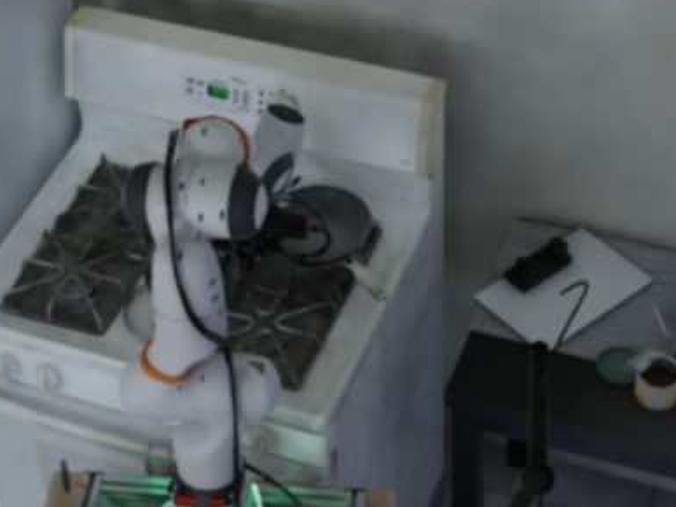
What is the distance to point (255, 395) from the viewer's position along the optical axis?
9.407ft

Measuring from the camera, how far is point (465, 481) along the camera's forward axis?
11.993 feet

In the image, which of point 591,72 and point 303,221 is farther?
point 591,72

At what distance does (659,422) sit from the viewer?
3.406 meters

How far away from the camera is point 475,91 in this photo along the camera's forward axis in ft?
11.903

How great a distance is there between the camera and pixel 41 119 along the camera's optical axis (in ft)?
12.025

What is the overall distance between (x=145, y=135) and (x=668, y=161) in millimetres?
1043

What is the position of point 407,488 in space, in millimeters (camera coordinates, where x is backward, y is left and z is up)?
(-3944, -149, -503)

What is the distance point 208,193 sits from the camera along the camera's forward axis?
8.920 ft

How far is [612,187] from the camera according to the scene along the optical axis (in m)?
3.670

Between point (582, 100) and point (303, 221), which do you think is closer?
point (303, 221)

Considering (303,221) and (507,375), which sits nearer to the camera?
(303,221)

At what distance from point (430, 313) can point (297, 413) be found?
2.032 ft

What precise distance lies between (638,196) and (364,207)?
569 millimetres

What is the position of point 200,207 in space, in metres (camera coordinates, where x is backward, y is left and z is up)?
(-2.719, 0.205, 0.069)

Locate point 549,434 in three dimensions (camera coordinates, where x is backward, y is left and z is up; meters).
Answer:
(-3.466, -0.396, -0.339)

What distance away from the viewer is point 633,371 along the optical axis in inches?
134.37

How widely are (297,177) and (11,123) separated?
2.045ft

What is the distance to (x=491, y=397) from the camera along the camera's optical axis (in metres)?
3.463

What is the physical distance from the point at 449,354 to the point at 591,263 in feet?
1.975

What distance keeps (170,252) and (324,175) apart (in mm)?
954
